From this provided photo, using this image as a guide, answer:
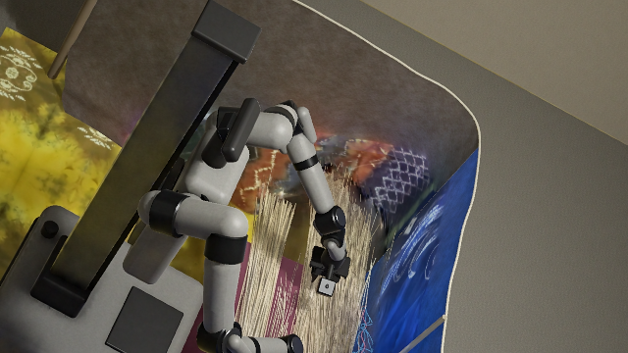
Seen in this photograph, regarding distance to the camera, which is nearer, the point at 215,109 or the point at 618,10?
the point at 215,109

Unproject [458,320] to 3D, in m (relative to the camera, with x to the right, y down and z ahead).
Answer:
(0.424, 0.421, 5.048)

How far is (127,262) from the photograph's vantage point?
158.28 inches

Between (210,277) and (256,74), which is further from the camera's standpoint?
(256,74)

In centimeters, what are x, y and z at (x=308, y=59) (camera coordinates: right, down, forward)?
(-1.4, -31.4, 461.9)

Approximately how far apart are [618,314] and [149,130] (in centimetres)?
213.9

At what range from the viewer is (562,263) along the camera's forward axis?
5376 millimetres

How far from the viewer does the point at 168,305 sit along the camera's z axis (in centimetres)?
436.9

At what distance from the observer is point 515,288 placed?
522.3 centimetres

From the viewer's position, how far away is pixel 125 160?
382.6 centimetres

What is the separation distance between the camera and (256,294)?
4.41m

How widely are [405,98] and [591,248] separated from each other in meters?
1.17

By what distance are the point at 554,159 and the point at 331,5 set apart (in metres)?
0.89

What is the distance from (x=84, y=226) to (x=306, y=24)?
0.89 m

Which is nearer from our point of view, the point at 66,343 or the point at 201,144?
the point at 201,144

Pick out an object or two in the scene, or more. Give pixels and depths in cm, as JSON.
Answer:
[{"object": "pole", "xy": [424, 333], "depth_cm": 410.7}]

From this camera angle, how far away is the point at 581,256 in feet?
17.82

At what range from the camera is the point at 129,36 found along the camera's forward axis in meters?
4.72
